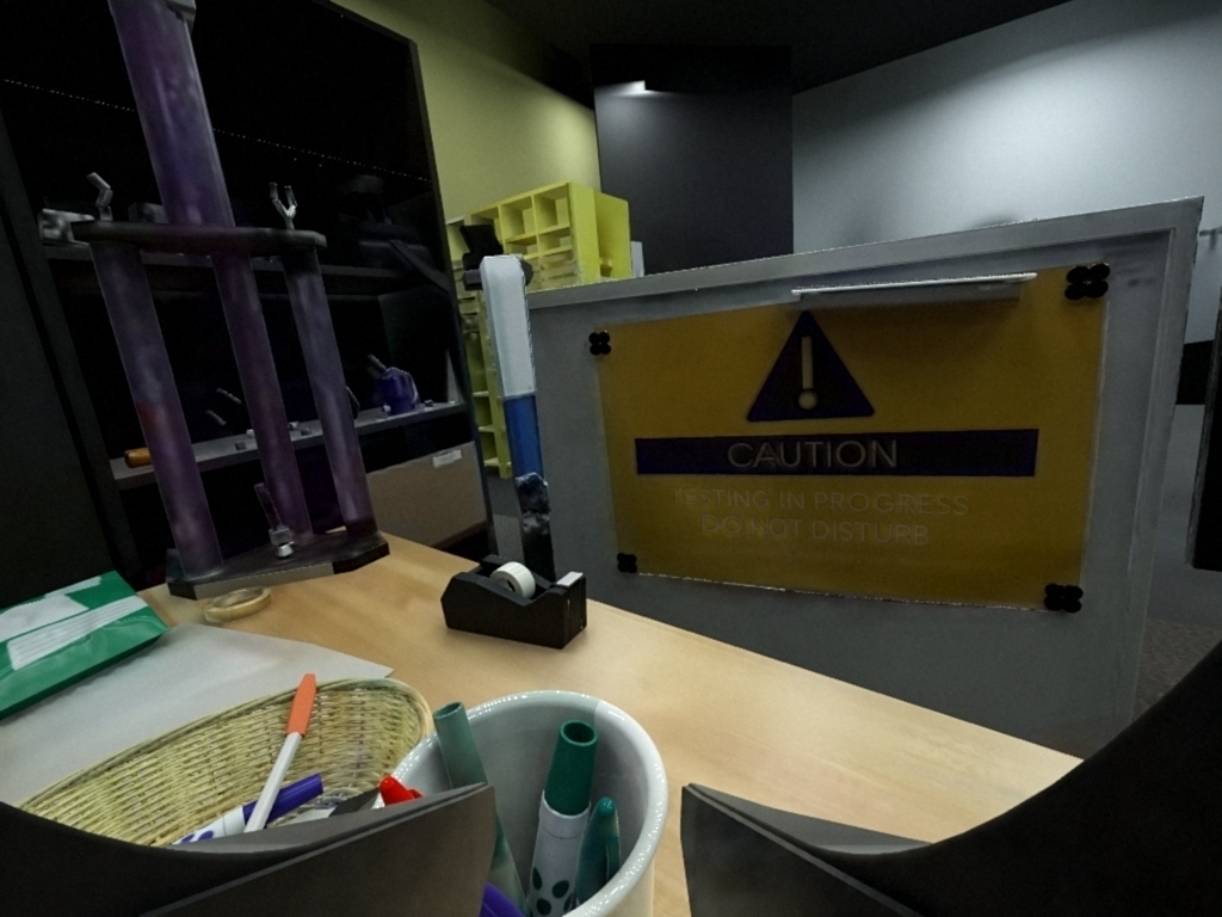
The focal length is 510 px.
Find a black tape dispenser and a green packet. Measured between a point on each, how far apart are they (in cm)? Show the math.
Black tape dispenser: pixel (562, 613), depth: about 45.4 cm
Green packet: pixel (44, 646), depth: about 46.9 cm
Difference in the image plane: about 47.5 cm
Depth difference = 46.9 - 45.4 = 1.5 cm
Distance = sqrt(difference in the image plane^2 + depth difference^2) = sqrt(47.5^2 + 1.5^2) = 47.5 cm
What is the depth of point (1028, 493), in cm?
91.3
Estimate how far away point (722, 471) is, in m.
1.136
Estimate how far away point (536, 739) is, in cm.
20.3
